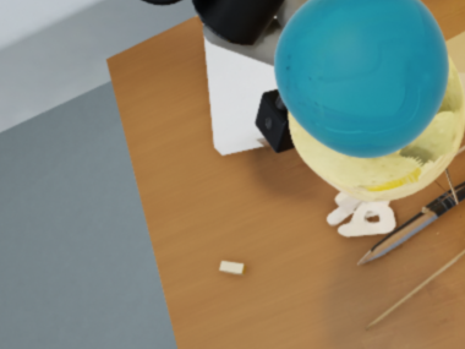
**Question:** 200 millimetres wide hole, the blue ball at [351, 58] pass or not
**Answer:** Yes.

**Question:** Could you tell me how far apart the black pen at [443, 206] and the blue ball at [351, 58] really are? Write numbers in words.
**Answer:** Three hundred eighty-seven millimetres.

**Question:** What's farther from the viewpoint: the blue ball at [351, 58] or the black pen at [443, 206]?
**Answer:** The black pen.

